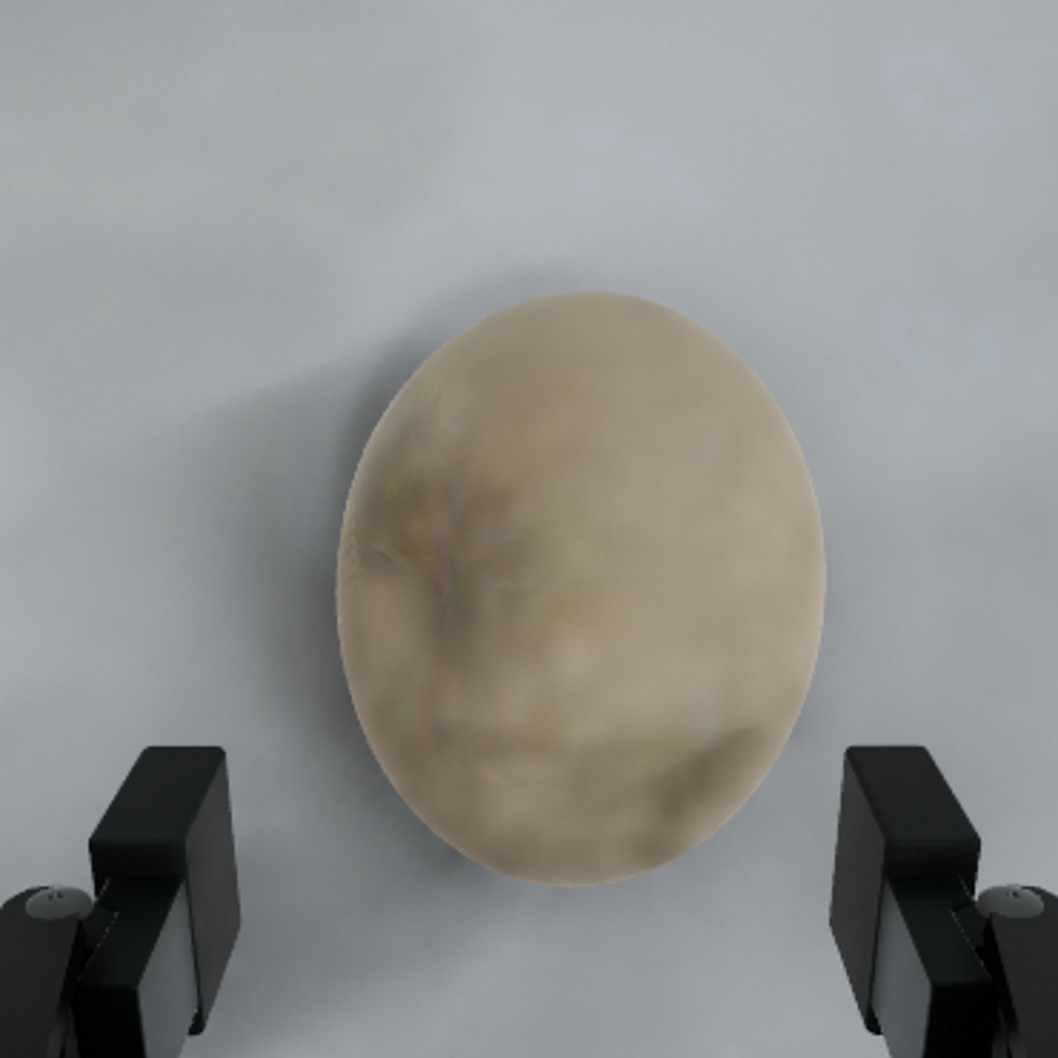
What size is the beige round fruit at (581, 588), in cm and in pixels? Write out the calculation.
True span ≈ 6.1 cm
Opposite edges: (581, 291), (581, 885)
Span in pixels = 885 - 291 = 594 px
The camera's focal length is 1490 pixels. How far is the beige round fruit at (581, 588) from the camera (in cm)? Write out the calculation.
Distance from the camera = focal length * true span / span in pixels = 1490 * 6.1 / 594 = 15.3 cm
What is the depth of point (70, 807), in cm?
18.4
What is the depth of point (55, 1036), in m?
0.098
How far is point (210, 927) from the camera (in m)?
0.128
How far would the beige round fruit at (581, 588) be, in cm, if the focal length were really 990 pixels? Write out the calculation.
Distance from the camera = focal length * true span / span in pixels = 990 * 6.1 / 594 = 10.2 cm
